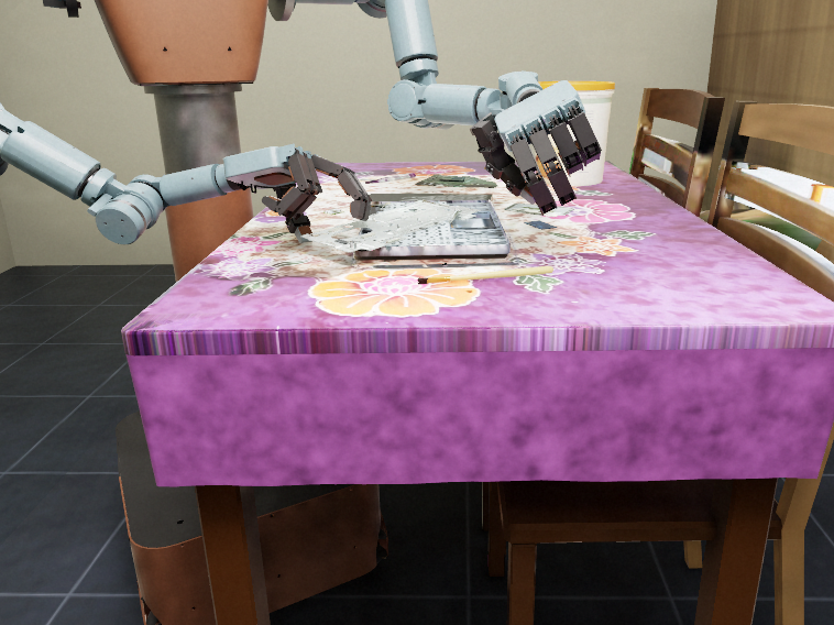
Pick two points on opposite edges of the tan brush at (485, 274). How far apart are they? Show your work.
Actual size ≈ 18.2 cm
Edge pixels: (418, 281), (553, 269)
Size in pixels = √((553 − 418)² + (281 − 269)²) = 136 px
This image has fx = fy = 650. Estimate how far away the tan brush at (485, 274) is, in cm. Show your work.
Depth = focal length × actual size ÷ size in pixels = 650 × 18.2 ÷ 136 = 87.0 cm
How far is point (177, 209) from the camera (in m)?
1.163
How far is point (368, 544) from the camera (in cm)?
131.2
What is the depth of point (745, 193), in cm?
108.9
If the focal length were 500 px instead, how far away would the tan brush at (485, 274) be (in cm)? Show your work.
Depth = focal length × actual size ÷ size in pixels = 500 × 18.2 ÷ 136 = 66.9 cm
